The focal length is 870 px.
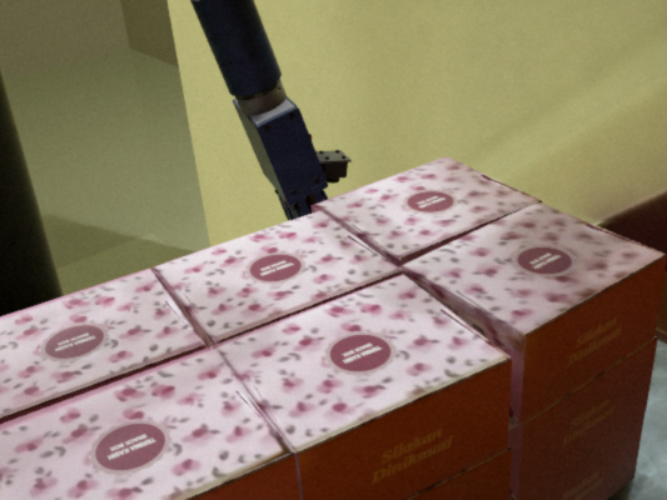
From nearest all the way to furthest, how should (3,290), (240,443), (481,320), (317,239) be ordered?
(240,443) < (481,320) < (317,239) < (3,290)

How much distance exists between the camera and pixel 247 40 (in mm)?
705

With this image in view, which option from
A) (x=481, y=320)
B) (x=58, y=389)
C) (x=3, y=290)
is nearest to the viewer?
(x=58, y=389)

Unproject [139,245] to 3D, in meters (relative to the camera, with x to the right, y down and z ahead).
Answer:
(-0.597, -0.013, 2.672)

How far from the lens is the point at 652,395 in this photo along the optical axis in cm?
78.3

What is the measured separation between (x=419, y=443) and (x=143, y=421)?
15.5cm

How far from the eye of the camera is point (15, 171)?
1.117 m

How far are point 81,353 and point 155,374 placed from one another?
0.058m

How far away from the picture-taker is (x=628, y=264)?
58.0 cm

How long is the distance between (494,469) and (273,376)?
152 millimetres

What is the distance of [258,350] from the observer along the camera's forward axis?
527 millimetres

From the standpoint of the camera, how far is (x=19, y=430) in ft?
1.577

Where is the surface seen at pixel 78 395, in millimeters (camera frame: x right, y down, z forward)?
(-148, 85, 504)

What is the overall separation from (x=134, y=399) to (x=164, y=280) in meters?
0.132

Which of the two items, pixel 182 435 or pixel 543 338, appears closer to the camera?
pixel 182 435

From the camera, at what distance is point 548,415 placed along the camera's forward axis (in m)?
0.569

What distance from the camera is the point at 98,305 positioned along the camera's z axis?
1.929 feet

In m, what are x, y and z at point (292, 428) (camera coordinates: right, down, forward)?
(-0.022, 0.095, 0.464)

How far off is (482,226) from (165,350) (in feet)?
0.829

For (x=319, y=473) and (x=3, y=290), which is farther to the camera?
(x=3, y=290)

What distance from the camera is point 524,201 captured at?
0.673 metres

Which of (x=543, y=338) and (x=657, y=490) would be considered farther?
(x=657, y=490)

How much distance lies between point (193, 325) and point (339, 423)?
6.10 inches
